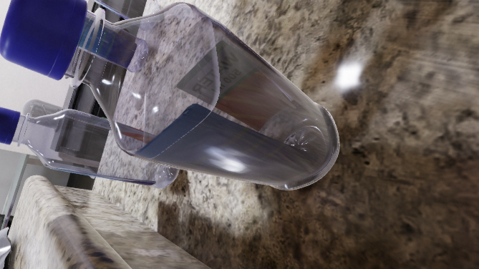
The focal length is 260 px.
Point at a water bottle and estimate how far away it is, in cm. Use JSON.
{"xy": [243, 105], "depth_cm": 10.6}
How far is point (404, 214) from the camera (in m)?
0.15
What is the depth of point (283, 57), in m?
0.24
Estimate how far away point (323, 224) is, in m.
0.18
